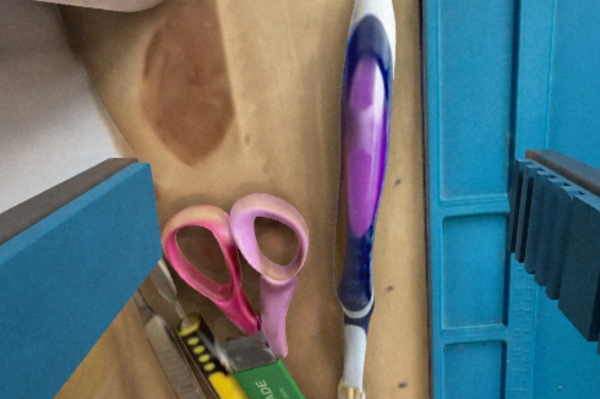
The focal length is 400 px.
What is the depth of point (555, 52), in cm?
13.8
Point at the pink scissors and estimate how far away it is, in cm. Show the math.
Position in the image: (282, 287)
Endpoints: (214, 302), (296, 209)
Size in pixels = √((296 − 214)² + (302 − 209)²) = 124 px
Actual size ≈ 4.9 cm
Depth = focal length × actual size ÷ size in pixels = 400 × 4.9 ÷ 124 = 15.8 cm
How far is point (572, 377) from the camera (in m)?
0.175
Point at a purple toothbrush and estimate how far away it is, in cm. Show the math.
Position in the image: (358, 196)
Endpoints: (336, 204), (379, 206)
Size in pixels = √((379 − 336)² + (206 − 204)²) = 43 px
Actual size ≈ 1.5 cm
Depth = focal length × actual size ÷ size in pixels = 400 × 1.5 ÷ 43 = 14.0 cm
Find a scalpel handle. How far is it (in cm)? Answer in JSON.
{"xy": [184, 394], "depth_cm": 17.3}
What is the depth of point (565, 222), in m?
0.065
